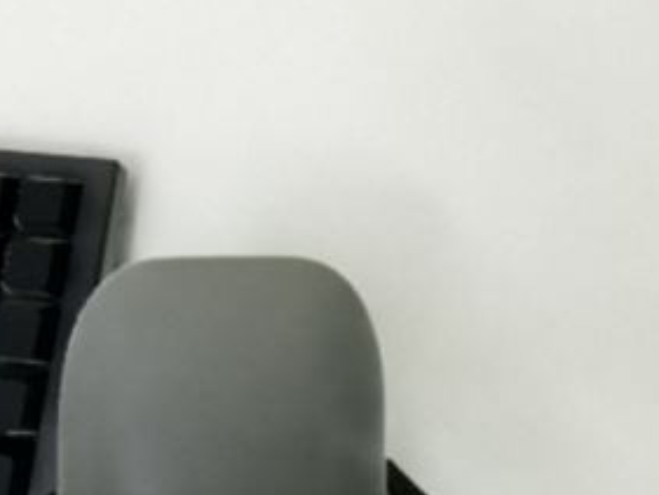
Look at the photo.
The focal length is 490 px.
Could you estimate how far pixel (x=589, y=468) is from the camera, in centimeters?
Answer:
The depth is 16.4 centimeters.
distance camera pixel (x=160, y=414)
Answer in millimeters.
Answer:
81 millimeters or so.
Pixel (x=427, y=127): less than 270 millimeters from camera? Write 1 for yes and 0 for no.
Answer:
1
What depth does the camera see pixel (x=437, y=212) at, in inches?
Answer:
Around 6.6 inches.
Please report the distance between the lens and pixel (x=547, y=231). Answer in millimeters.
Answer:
Around 171 millimeters.
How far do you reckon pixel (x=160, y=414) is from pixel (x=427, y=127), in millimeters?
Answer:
It's about 129 millimeters.
